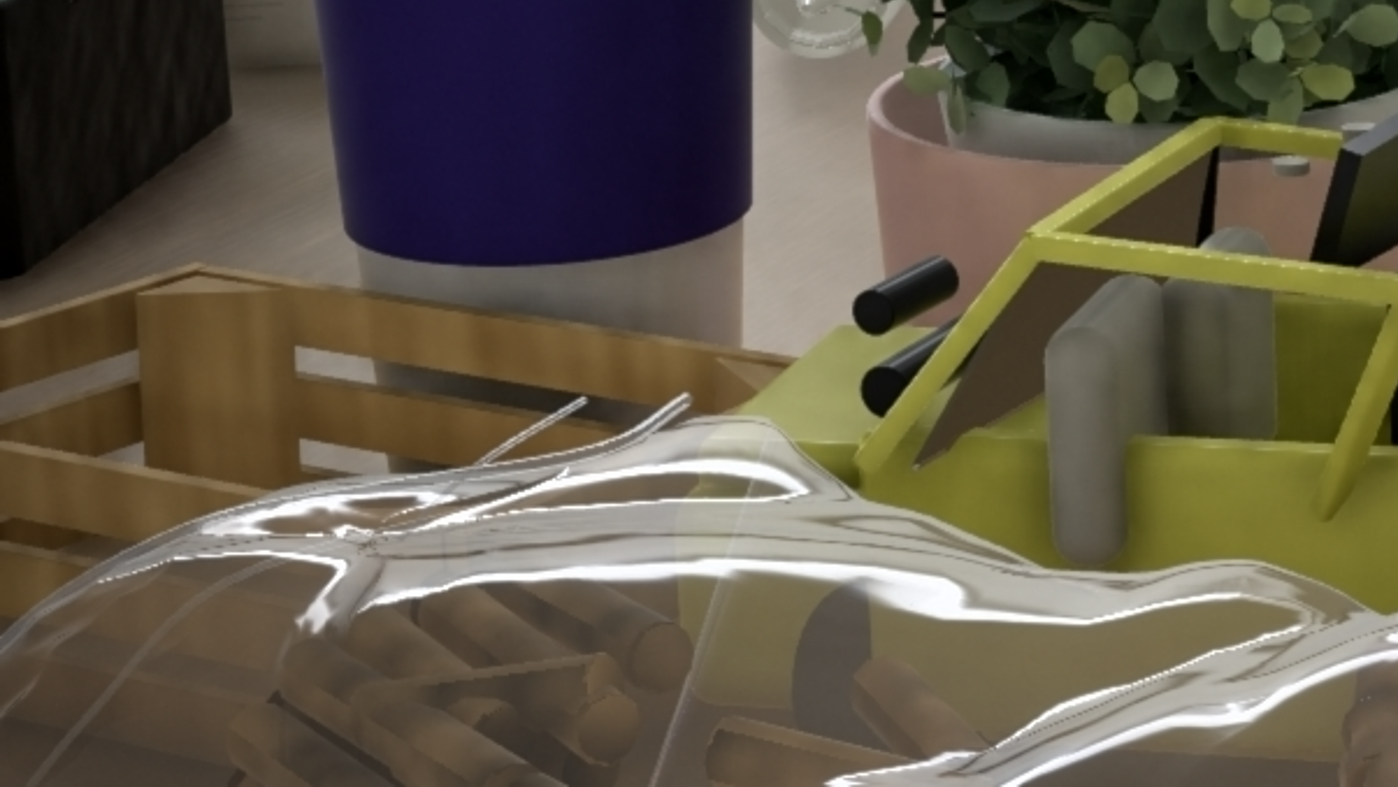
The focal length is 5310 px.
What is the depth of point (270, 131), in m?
1.386
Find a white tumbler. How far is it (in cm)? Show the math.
Position in the image: (484, 91)
Opposite edges: (315, 18), (751, 18)
Span in pixels = 751 - 315 = 436 px
True span: about 8.4 cm
Distance from the camera = focal length * true span / span in pixels = 5310 * 8.4 / 436 = 102.3 cm
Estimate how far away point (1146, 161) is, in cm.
88.7
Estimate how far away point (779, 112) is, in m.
1.385
